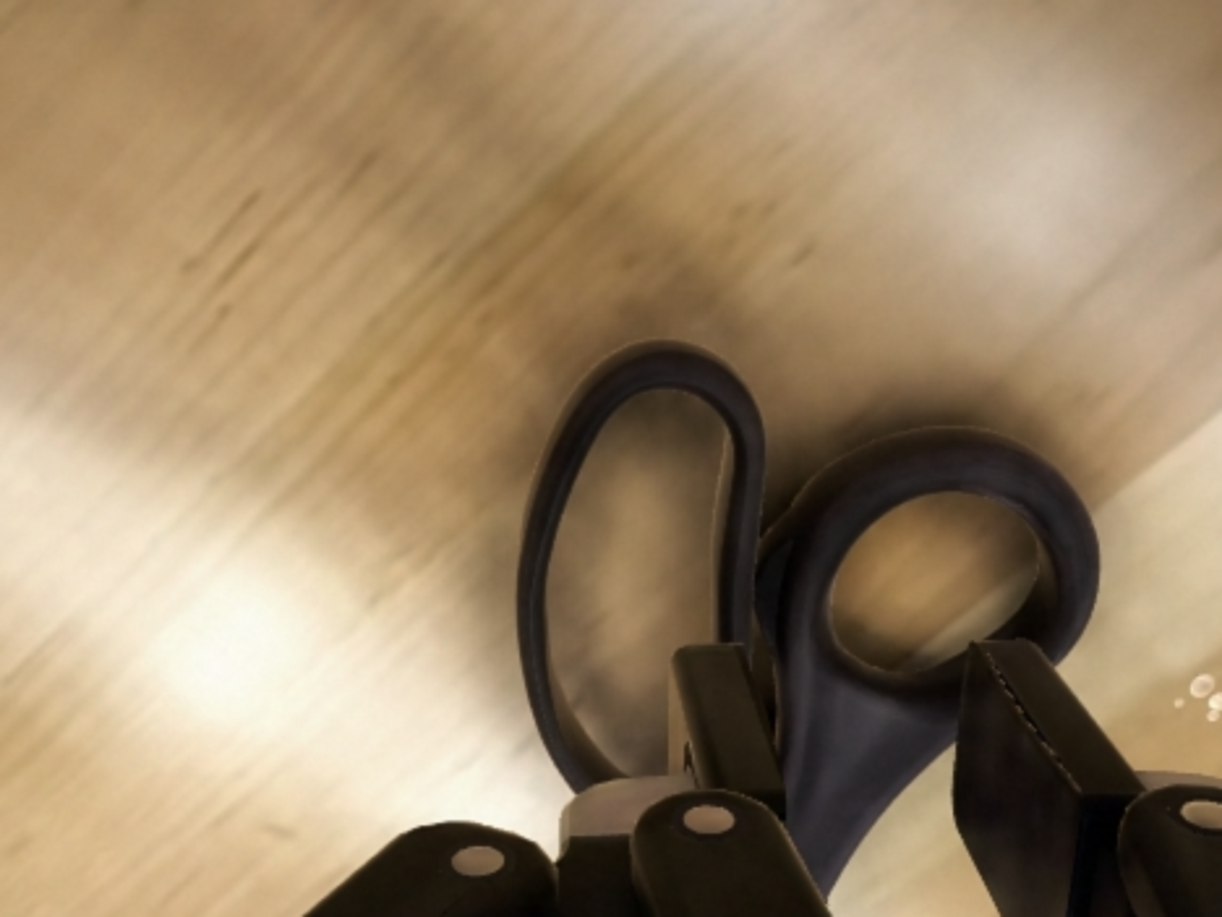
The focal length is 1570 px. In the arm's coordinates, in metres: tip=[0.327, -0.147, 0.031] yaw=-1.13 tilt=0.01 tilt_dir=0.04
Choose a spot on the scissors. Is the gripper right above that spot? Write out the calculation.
Scissors: pixel (836, 724)
Going straight down, the gripper lands at: (806, 628)
Error right in the picture ≈ 0.005 m
Error up in the picture ≈ -0.013 m
Picture right, in the arm's axes = (cos(yaw), sin(yaw)) = (cos(-1.13), sin(-1.13)) = (0.427, -0.904)
Picture up, in the arm's axes = (-sin(yaw), cos(yaw)) = (0.904, 0.427)
Move = error right × picture right + error up × picture up = 0.005 × (0.427, -0.904) + (-0.013) × (0.904, 0.427) = (-0.010, -0.010) m
New position = tip + move = (0.327, -0.147) + (-0.010, -0.010) = (0.317, -0.157) m
Distance to move = √((-0.010)² + (-0.010)²) = 0.014 m
Lined up (within 0.02 m)? 0.014 < 0.02, so yes
